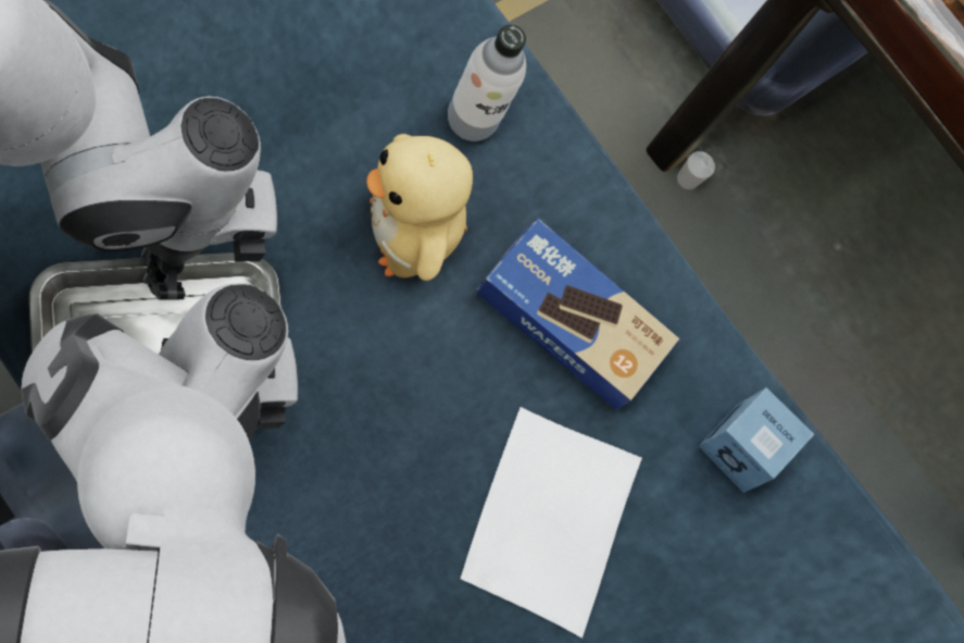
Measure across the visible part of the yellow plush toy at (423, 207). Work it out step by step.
Physical size ≈ 10.6 cm
Endpoints: (369, 201), (466, 212)
Size in pixels = √((466 - 369)² + (212 - 201)²) = 98 px
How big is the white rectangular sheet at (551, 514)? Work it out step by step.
Physical size ≈ 20.1 cm
Endpoints: (521, 606), (579, 433)
Size in pixels = √((579 - 521)² + (606 - 433)²) = 182 px
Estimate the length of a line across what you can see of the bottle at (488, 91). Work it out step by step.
Physical size ≈ 6.2 cm
Endpoints: (460, 78), (510, 102)
Size in pixels = √((510 - 460)² + (102 - 78)²) = 55 px
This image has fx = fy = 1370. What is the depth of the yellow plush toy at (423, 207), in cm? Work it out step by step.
Distance from the camera = focal length · physical size / size in pixels = 1370 · 10.6 / 98 = 148.2 cm
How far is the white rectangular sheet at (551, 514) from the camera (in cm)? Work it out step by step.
Distance from the camera = focal length · physical size / size in pixels = 1370 · 20.1 / 182 = 151.3 cm
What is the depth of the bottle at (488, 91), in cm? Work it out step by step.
Distance from the camera = focal length · physical size / size in pixels = 1370 · 6.2 / 55 = 154.4 cm
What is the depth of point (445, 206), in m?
1.386
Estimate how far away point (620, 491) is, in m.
1.510
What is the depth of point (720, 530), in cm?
152.3
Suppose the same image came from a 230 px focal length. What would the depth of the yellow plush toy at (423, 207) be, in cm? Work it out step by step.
Distance from the camera = focal length · physical size / size in pixels = 230 · 10.6 / 98 = 24.9 cm
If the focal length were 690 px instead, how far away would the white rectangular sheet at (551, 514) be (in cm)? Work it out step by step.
Distance from the camera = focal length · physical size / size in pixels = 690 · 20.1 / 182 = 76.2 cm
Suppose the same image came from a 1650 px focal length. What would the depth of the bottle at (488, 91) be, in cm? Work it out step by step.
Distance from the camera = focal length · physical size / size in pixels = 1650 · 6.2 / 55 = 186.0 cm
